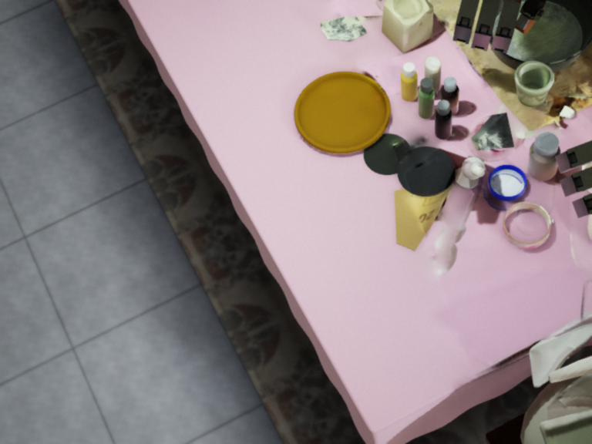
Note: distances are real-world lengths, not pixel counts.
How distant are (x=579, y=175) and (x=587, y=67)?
1.833ft

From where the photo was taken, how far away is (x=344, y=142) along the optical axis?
215.1 centimetres

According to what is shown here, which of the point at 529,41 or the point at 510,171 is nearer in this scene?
the point at 510,171

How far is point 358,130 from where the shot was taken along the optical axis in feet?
7.091

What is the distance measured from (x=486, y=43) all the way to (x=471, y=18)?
0.069 meters

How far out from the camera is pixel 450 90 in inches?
82.24

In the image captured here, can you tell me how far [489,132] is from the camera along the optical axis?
2134 millimetres

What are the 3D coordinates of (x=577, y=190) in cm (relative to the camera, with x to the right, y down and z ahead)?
(44.9, -5.1, 170.6)

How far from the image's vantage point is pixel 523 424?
2.016 meters

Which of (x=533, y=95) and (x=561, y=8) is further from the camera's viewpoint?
(x=561, y=8)

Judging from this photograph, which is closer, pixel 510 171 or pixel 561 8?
pixel 510 171

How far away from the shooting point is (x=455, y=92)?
2100 millimetres

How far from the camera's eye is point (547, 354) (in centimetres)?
188.2

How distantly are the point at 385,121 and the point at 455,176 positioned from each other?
0.608 ft

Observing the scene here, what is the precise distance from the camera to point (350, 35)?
7.482 feet

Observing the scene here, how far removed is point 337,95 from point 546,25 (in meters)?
0.466

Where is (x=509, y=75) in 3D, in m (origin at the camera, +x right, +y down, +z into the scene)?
(0.437, -0.300, 2.193)
